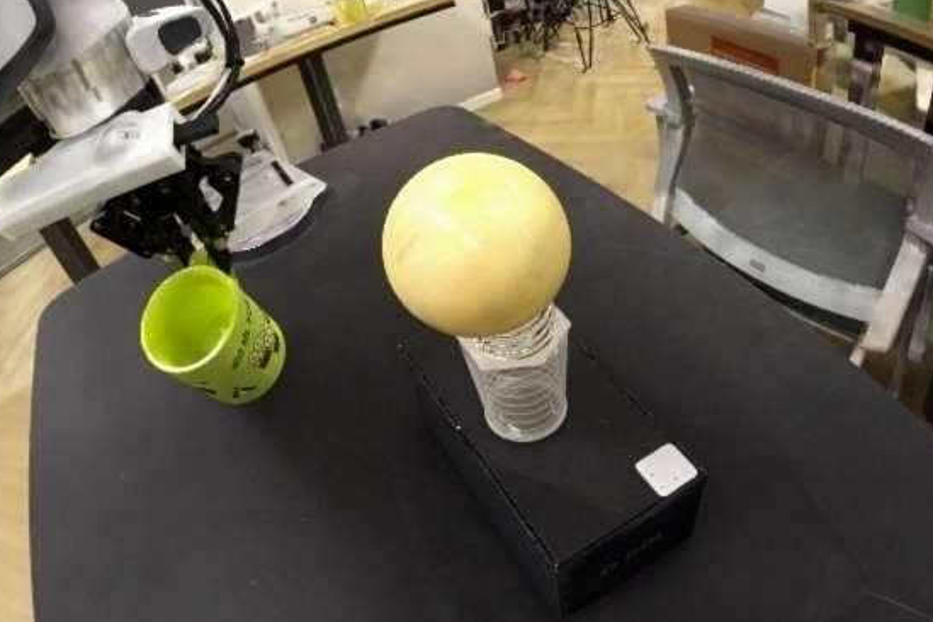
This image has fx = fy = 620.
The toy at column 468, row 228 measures 58 mm across.
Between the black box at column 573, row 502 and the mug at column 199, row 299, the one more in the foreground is the black box.
